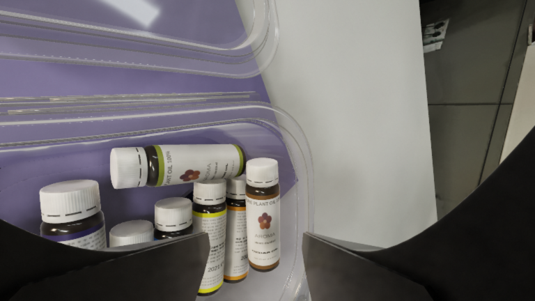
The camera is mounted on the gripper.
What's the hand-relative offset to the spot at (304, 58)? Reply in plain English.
That's 4.1 centimetres to the right, 6.8 centimetres up and 15.9 centimetres forward.
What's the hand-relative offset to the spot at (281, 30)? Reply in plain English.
That's 1.8 centimetres to the right, 9.3 centimetres up and 14.6 centimetres forward.
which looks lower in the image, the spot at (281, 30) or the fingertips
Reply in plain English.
The fingertips are lower in the image.
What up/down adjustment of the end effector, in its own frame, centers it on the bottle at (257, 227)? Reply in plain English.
The TCP, moving up or down in gripper coordinates to center on the bottle at (257, 227), needs to go 2.3 centimetres down.
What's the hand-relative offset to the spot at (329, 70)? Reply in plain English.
That's 7.3 centimetres to the right, 5.4 centimetres up and 18.4 centimetres forward.
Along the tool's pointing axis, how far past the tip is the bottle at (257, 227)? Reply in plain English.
Still 3.1 centimetres.
